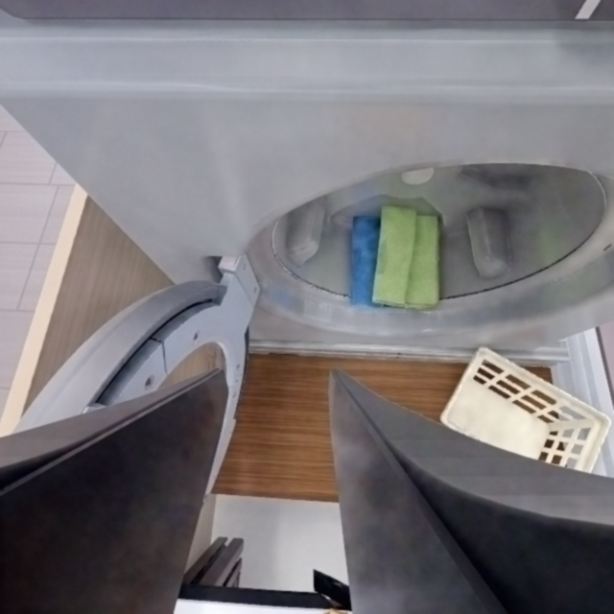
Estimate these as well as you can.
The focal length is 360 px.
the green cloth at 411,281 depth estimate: 0.364 meters
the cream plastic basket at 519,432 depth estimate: 0.429 meters
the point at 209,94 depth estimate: 0.116 meters
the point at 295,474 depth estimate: 0.422 meters
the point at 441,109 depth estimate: 0.116 meters
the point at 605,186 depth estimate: 0.192 meters
